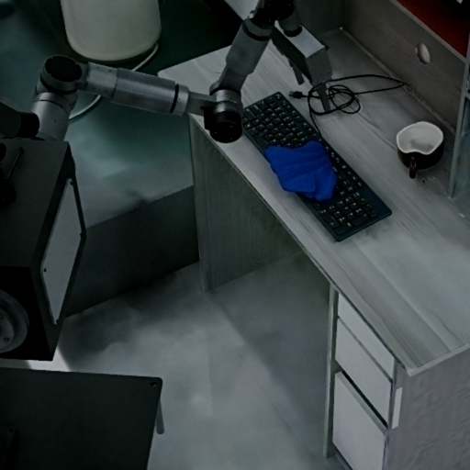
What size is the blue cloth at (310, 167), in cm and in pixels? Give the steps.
True size: about 11.8 cm
Edges: (280, 182), (329, 158)
Size in the image = sqrt((329 - 280)^2 + (182 - 158)^2) = 55 px
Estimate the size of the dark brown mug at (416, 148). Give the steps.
True size: about 10.5 cm
Edges: (399, 159), (442, 134)
Size in the image = sqrt((442 - 399)^2 + (159 - 134)^2) = 50 px
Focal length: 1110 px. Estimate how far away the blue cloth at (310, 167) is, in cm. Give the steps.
Distance from the camera = focal length * true size / size in the image = 1110 * 11.8 / 55 = 238.1 cm
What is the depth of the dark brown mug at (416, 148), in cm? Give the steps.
Distance from the camera = focal length * true size / size in the image = 1110 * 10.5 / 50 = 233.1 cm
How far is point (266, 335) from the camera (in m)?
2.962
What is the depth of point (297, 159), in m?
2.316
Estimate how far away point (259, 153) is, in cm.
238.7
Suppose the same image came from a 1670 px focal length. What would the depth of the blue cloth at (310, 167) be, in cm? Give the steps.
Distance from the camera = focal length * true size / size in the image = 1670 * 11.8 / 55 = 358.3 cm
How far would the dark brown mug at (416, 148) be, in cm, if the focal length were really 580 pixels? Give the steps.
Distance from the camera = focal length * true size / size in the image = 580 * 10.5 / 50 = 121.8 cm
